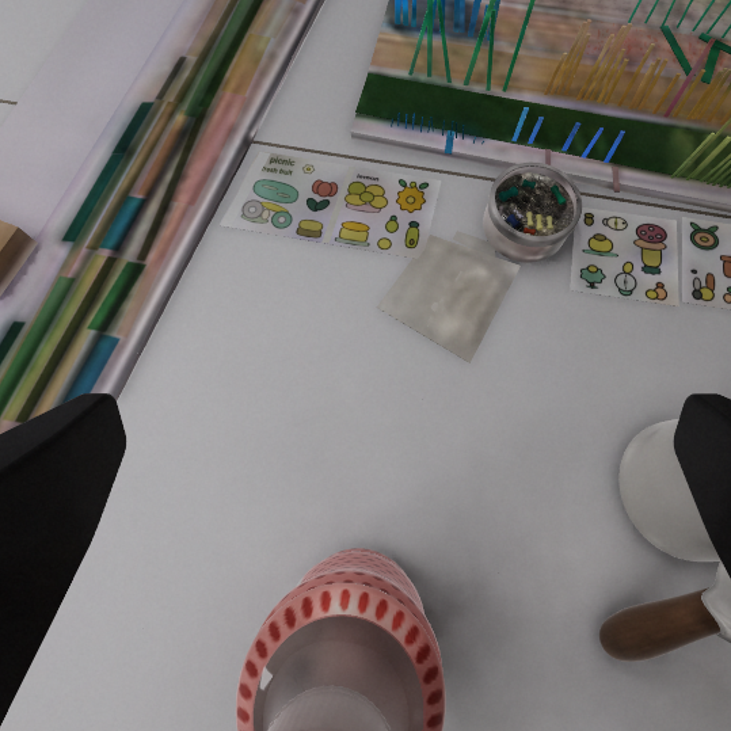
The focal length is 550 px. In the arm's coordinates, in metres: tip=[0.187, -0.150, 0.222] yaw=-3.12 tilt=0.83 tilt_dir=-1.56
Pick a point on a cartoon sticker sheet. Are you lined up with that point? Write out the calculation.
Cartoon sticker sheet: at (606, 254)
Going straight down, the gripper lands at: (388, 500)
Gap right in the picture ≈ 0.155 m
Gap up in the picture ≈ 0.165 m
Picture right, in the arm's axes = (cos(yaw), sin(yaw)) = (cos(-3.12), sin(-3.12)) = (-1.000, -0.022)
Picture up, in the arm's axes = (-sin(yaw), cos(yaw)) = (0.022, -1.000)
Move = gap right × picture right + gap up × picture up = 0.155 × (-1.000, -0.022) + 0.165 × (0.022, -1.000) = (-0.151, -0.168) m
Target = tip + move = (0.187, -0.150) + (-0.151, -0.168) = (0.036, -0.318) m
Distance to move = √((-0.151)² + (-0.168)²) = 0.226 m
Lined up (within 0.02 m)? 0.226 ≥ 0.02, so no
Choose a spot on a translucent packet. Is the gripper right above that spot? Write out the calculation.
Translucent packet: at (449, 294)
Going straight down, the gripper lands at: (388, 500)
Gap right in the picture ≈ 0.042 m
Gap up in the picture ≈ 0.132 m
Picture right, in the arm's axes = (cos(yaw), sin(yaw)) = (cos(-3.12), sin(-3.12)) = (-1.000, -0.022)
Picture up, in the arm's axes = (-sin(yaw), cos(yaw)) = (0.022, -1.000)
Move = gap right × picture right + gap up × picture up = 0.042 × (-1.000, -0.022) + 0.132 × (0.022, -1.000) = (-0.039, -0.133) m
Target = tip + move = (0.187, -0.150) + (-0.039, -0.133) = (0.148, -0.283) m
Distance to move = √((-0.039)² + (-0.133)²) = 0.139 m
Lined up (within 0.02 m)? 0.139 ≥ 0.02, so no
